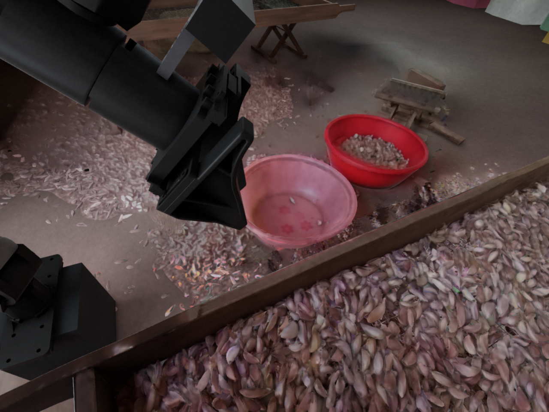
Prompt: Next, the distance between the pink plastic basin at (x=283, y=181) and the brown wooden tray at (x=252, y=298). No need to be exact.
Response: 66 centimeters.

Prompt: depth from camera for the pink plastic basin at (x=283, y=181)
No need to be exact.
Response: 97 centimeters.

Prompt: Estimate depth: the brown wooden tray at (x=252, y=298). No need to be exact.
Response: 35 centimeters.

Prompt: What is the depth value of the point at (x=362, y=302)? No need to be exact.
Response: 40 centimeters.

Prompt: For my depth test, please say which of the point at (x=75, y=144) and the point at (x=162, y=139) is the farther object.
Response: The point at (x=75, y=144).

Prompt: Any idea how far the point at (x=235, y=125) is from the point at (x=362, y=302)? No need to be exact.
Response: 32 centimeters.

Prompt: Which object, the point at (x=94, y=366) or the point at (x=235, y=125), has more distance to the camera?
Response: The point at (x=94, y=366).

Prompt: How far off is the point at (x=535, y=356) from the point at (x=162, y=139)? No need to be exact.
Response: 50 centimeters.

